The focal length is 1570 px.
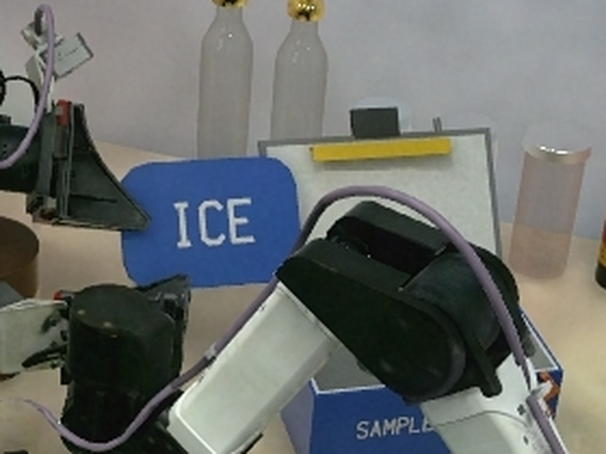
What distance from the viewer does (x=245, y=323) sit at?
1.035 m

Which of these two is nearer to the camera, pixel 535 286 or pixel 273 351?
pixel 273 351

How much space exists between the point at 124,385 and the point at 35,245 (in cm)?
33.5

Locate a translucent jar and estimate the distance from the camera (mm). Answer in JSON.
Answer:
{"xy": [550, 204], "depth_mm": 1575}

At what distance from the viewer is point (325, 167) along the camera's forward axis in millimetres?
1413

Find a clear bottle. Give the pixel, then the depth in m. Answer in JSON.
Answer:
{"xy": [299, 122], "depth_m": 1.612}

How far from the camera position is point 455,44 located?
5.504 ft

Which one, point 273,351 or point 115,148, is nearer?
point 273,351

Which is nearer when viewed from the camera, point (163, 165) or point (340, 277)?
point (340, 277)

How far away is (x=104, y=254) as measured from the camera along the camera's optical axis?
1.610 meters

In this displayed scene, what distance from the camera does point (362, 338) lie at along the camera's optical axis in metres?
0.933

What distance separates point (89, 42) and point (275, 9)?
0.231 metres

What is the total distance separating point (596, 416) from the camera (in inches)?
56.29

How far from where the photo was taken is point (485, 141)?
4.770ft

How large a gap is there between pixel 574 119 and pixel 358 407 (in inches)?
20.81

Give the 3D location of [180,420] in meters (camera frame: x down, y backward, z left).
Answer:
(0.130, -1.059, 0.082)

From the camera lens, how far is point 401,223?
0.983m

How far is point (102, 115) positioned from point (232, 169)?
49.7cm

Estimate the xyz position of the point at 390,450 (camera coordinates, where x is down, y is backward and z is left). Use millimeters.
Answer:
(189, -1328, -74)
